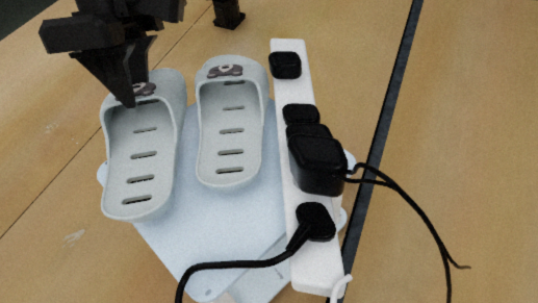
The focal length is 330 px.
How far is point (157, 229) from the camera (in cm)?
36.5
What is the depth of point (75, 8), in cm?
94.9
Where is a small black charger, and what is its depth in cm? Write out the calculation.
Position in the image: (289, 60)
Opposite edges: (269, 65), (301, 65)
Apparent span = 301 − 269 = 32 px
True span ≈ 4.2 cm
Distance = focal length × true span / apparent span = 330 × 4.2 / 32 = 43.3 cm
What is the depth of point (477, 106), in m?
0.649
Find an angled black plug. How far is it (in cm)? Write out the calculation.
Position in the image: (319, 228)
Opposite edges: (298, 206), (311, 241)
Apparent span = √((311 − 298)² + (241 − 206)²) = 37 px
True span ≈ 3.6 cm
Distance = focal length × true span / apparent span = 330 × 3.6 / 37 = 32.1 cm
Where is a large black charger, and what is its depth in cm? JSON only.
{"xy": [313, 173], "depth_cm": 30.3}
